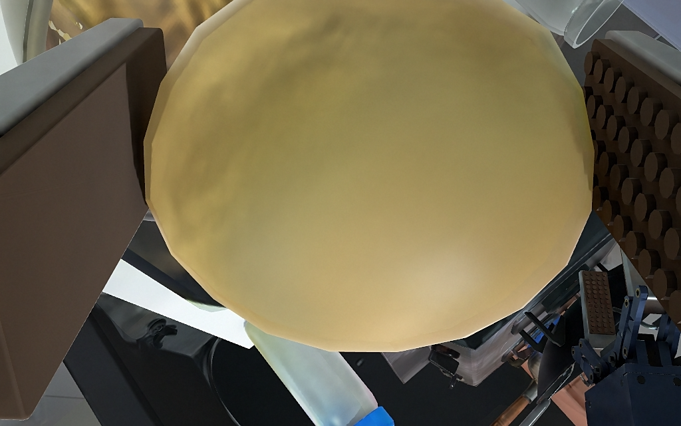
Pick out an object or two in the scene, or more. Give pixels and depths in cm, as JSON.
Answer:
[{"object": "potato", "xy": [282, 167], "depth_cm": 6.8}]

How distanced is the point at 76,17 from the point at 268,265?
0.755 feet

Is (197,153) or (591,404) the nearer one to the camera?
(197,153)

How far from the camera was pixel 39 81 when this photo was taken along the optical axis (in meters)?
0.065

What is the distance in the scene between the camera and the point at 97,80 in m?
0.069

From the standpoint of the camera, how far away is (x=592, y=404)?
48.5 centimetres

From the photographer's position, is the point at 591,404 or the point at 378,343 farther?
the point at 591,404

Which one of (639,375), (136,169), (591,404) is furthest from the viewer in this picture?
(591,404)

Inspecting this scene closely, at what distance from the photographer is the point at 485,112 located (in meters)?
0.070

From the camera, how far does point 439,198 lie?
7.0cm

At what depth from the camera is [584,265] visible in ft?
3.359

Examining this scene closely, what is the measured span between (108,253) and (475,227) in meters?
0.039

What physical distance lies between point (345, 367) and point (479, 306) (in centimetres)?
60.1

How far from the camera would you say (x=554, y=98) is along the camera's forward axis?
0.073m

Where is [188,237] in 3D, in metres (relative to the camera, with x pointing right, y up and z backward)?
(-0.017, -0.003, -0.076)

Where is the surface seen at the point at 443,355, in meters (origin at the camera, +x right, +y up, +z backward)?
(0.160, -0.223, -1.046)

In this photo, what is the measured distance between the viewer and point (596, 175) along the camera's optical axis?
8.9cm
